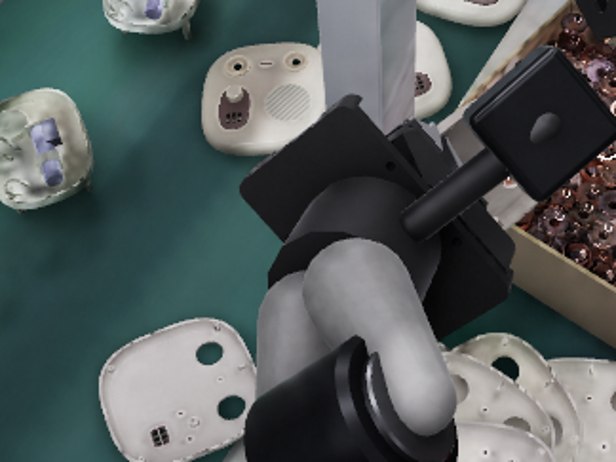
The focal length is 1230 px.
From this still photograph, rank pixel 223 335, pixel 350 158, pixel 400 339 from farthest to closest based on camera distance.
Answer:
pixel 223 335 > pixel 350 158 > pixel 400 339

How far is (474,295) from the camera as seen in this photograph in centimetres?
49.1

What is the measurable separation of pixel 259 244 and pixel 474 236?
17.73 inches

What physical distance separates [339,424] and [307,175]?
13.3 centimetres

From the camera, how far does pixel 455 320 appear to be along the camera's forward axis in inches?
19.67

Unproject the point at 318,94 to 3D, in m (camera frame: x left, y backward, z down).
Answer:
(-0.008, -0.971, -0.108)

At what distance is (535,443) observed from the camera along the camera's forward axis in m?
0.772

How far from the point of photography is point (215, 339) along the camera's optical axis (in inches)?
34.63

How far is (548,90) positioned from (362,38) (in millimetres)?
205

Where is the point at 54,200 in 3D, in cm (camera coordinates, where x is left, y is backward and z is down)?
(18.7, -91.3, -2.3)

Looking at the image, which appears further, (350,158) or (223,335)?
(223,335)

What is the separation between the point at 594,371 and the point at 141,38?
1.541 ft

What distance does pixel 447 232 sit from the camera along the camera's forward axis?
482 mm

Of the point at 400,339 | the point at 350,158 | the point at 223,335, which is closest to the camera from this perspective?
the point at 400,339

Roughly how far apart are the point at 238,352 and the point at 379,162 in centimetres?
41.6

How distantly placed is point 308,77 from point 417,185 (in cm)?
51.8

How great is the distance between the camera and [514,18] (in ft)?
3.348

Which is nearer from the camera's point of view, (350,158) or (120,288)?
(350,158)

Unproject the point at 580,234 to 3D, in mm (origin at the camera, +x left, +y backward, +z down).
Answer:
(-188, -849, 3)

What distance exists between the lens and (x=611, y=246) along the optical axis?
0.815m

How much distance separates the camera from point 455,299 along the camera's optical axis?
0.495m

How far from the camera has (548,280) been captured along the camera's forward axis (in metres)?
0.843
